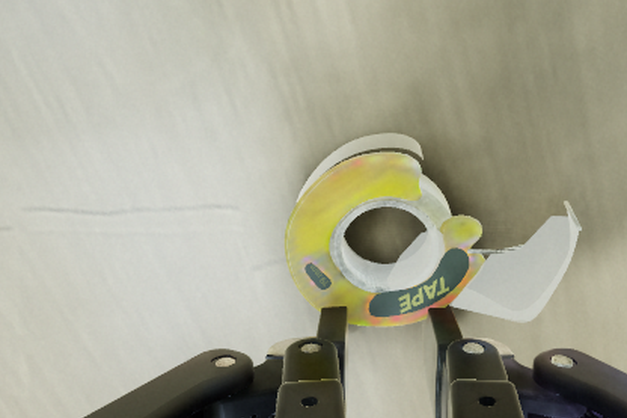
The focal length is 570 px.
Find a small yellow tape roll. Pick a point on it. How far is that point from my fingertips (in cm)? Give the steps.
Where the fingertips would meet: at (385, 324), depth ≈ 17.5 cm
Small yellow tape roll: at (511, 275), depth ≈ 15.8 cm
Forward = object depth − fingertip depth = 15.8 − 17.5 = -1.7 cm
Right of the fingertips ≈ 3.4 cm
Down from the fingertips ≈ -1.8 cm
Distance = √(forward² + right² + down²) = √((-1.7)² + 3.4² + (-1.8)²) = 4.2 cm
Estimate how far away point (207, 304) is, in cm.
18.0
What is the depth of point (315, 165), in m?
0.163
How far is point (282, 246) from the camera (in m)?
0.173
